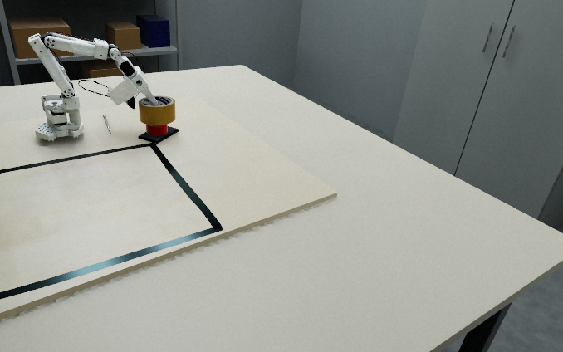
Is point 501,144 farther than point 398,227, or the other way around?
point 501,144

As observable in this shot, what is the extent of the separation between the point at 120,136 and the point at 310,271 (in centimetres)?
64.7

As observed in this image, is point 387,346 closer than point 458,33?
Yes

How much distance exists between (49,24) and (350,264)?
2.46 m

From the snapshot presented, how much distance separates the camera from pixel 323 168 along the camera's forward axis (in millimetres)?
1038

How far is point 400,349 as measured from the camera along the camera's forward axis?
1.931 feet

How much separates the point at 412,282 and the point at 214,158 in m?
0.54

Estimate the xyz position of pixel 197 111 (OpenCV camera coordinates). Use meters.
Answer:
(-0.261, -0.199, 1.259)

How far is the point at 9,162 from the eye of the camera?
2.958ft

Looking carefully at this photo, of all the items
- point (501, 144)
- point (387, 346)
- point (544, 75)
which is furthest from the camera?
point (501, 144)

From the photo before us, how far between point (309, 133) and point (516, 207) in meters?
1.37

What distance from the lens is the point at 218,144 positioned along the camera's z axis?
1.07m

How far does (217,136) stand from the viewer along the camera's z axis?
1116 millimetres

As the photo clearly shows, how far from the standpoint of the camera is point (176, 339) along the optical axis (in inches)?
22.21

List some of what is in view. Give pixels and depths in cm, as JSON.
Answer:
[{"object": "large yellow tape roll", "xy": [168, 108], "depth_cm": 102.1}, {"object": "flat black slab", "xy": [148, 136], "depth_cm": 105.8}]

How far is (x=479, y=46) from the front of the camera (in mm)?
2003

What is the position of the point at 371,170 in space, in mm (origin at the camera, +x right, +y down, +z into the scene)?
(229, -14, 1050)

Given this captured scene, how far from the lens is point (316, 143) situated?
45.85 inches
